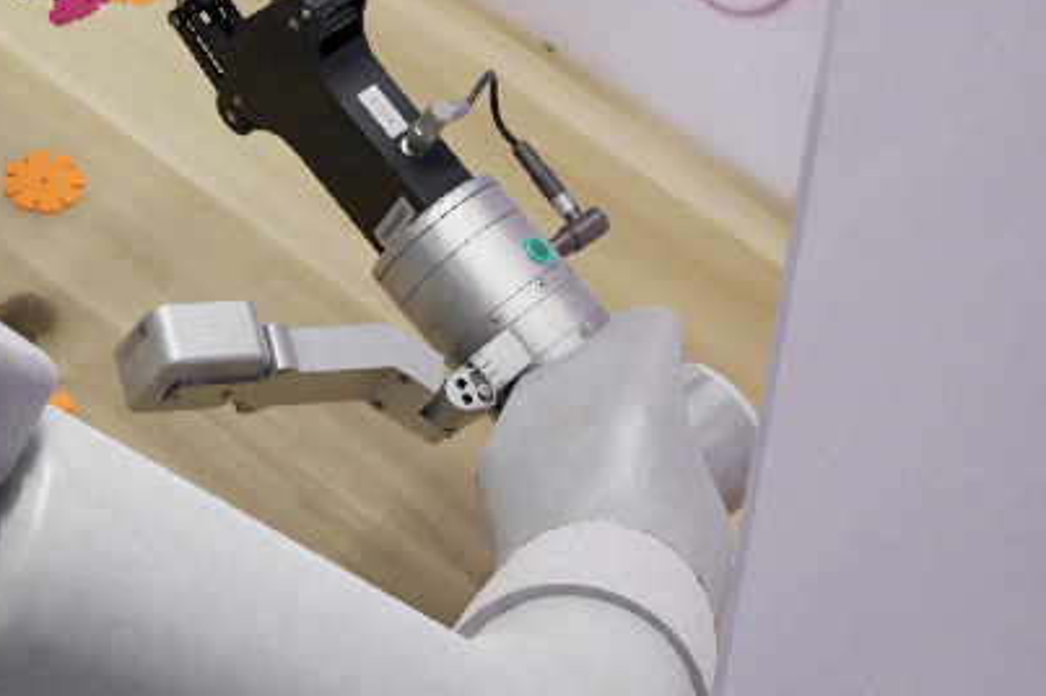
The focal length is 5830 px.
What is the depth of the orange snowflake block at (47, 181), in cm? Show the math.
Physical span ≈ 3.2 cm
Endpoints: (2, 181), (83, 181)
Span in pixels = 83 - 2 = 81 px
Distance = focal length × physical span / span in pixels = 5830 × 3.2 / 81 = 230.3 cm
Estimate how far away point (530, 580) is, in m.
1.847
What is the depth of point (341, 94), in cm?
209.6
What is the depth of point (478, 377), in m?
2.070
